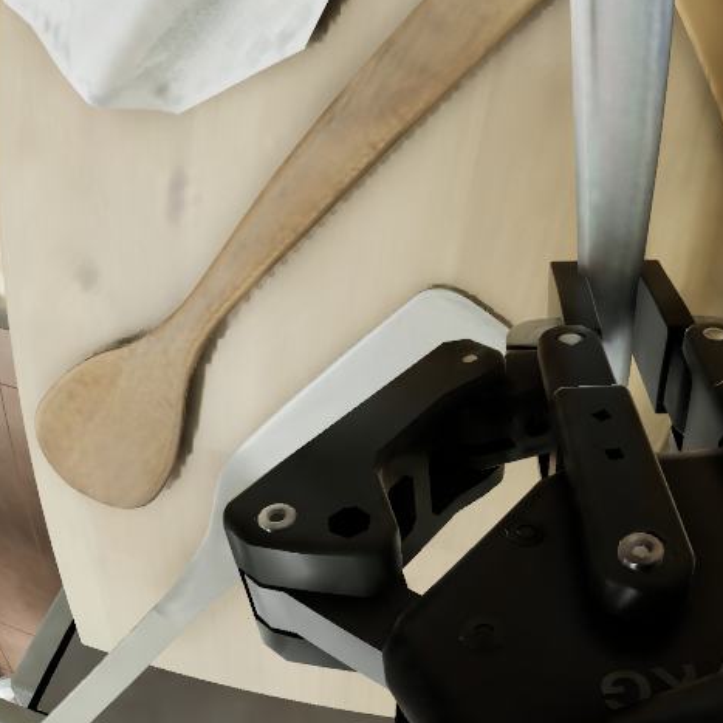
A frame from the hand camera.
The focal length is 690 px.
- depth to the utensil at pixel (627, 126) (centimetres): 13
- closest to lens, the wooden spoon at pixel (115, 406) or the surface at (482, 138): surface at (482, 138)
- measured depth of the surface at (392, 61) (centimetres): 20
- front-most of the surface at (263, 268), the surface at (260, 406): surface at (263, 268)
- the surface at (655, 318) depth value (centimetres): 13
